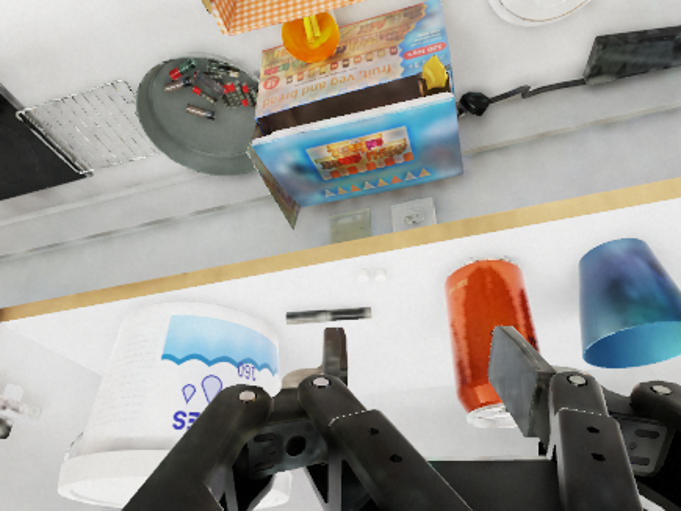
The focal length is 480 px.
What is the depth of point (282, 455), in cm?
12.0
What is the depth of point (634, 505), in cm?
7.9
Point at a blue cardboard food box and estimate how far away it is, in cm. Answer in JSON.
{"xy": [318, 155], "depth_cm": 68.7}
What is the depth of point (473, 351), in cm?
34.5
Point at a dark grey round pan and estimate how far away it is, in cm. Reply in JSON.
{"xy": [229, 143], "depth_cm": 92.1}
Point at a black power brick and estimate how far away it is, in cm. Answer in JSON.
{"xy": [623, 57], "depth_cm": 74.8}
